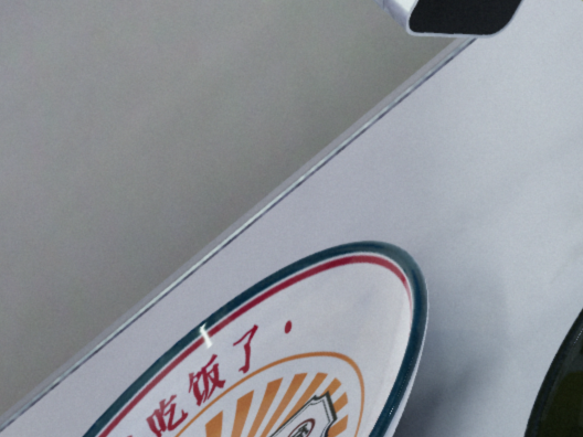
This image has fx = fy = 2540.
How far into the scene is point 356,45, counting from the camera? 92.2 cm
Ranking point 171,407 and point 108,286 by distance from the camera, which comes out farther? Point 108,286
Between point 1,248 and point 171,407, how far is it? 22.7 cm
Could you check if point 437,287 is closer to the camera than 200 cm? Yep
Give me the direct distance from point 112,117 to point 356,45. 9.4 cm
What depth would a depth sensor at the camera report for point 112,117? 93.9 cm
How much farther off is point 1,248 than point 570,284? 32.0 cm
